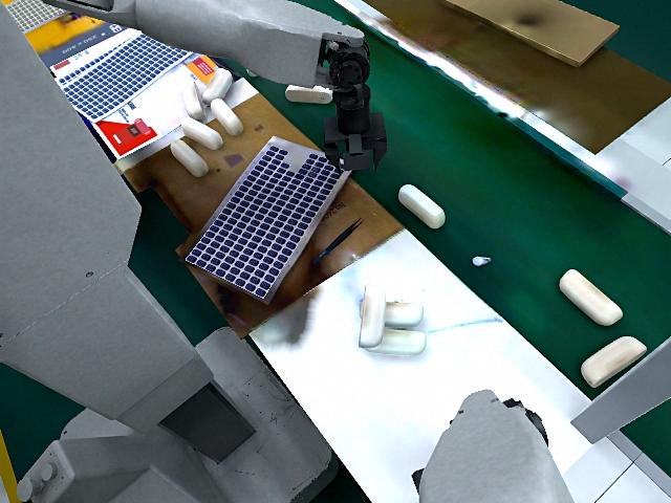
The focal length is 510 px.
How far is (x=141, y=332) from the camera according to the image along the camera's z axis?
68.3cm

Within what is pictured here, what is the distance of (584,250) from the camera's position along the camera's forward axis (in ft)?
3.037

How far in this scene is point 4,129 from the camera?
0.402m

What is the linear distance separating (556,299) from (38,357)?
2.555 ft

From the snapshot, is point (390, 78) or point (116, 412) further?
point (390, 78)

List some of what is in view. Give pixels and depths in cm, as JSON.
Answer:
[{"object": "white rounded block", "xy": [194, 94], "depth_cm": 117.9}, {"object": "dark blue label sheet", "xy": [287, 218], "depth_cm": 100.7}, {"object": "white rounded bar", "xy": [587, 293], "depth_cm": 84.5}]

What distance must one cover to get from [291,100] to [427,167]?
1.193 feet

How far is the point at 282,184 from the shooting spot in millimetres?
1058

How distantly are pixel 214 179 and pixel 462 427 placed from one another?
0.826 meters

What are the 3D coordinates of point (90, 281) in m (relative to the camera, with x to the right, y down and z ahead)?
(-0.270, 0.033, 0.564)

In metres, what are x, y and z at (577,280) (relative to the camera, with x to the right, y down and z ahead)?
(0.405, 0.048, 0.858)

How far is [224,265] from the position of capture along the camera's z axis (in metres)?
0.970

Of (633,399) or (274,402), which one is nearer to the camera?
(633,399)

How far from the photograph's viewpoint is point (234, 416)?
1.164 metres

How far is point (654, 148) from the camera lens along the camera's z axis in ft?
3.391

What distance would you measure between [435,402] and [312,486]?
64.4 cm

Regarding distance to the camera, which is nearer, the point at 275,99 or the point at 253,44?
the point at 253,44

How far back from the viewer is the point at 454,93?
3.823ft
